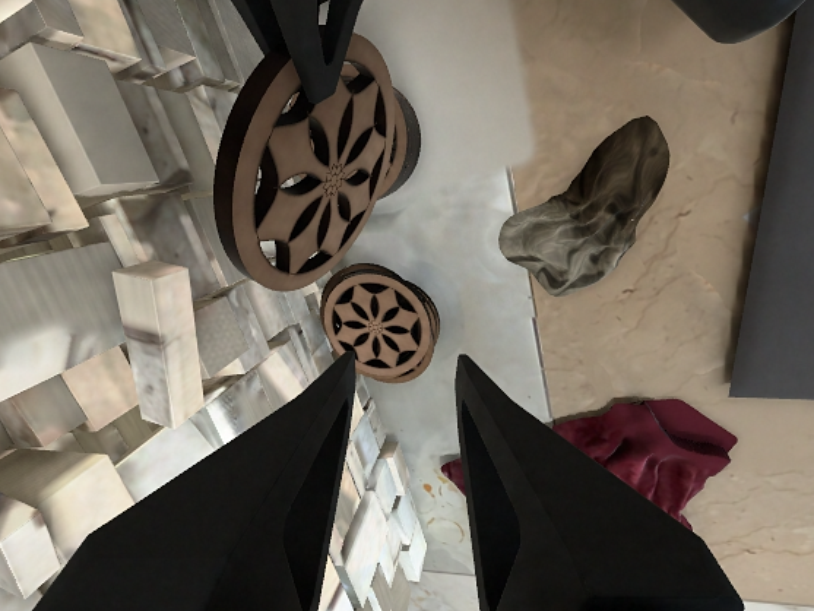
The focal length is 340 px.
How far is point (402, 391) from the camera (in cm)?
54.1
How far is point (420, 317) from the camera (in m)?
0.395
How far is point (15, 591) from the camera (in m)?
0.190
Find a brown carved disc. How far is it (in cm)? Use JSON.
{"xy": [271, 142], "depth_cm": 13.4}
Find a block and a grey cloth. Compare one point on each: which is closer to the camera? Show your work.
Block: at (135, 70), depth ≈ 26.8 cm
Grey cloth: at (627, 179), depth ≈ 36.3 cm
Depths: 26.8 < 36.3
Answer: block
